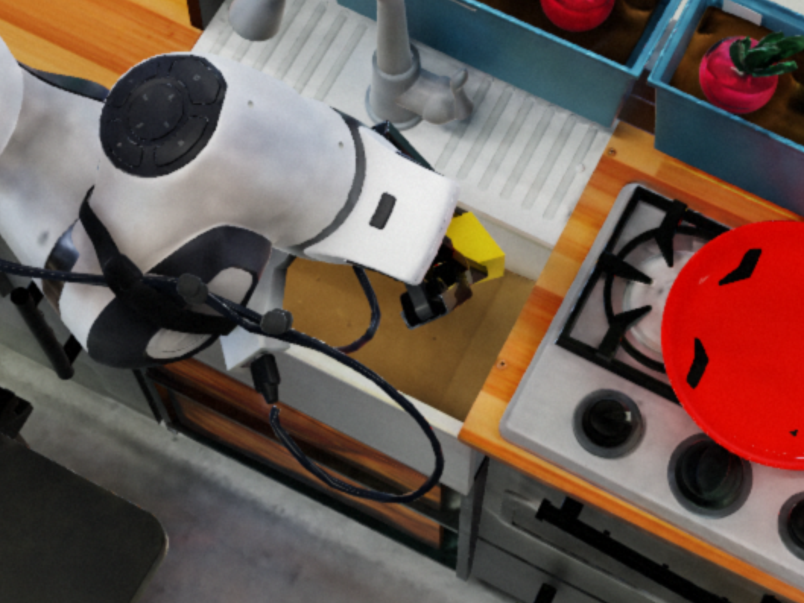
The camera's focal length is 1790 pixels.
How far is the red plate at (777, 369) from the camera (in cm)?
129.2
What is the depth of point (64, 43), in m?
1.392
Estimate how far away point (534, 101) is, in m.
1.395
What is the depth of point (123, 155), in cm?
90.6
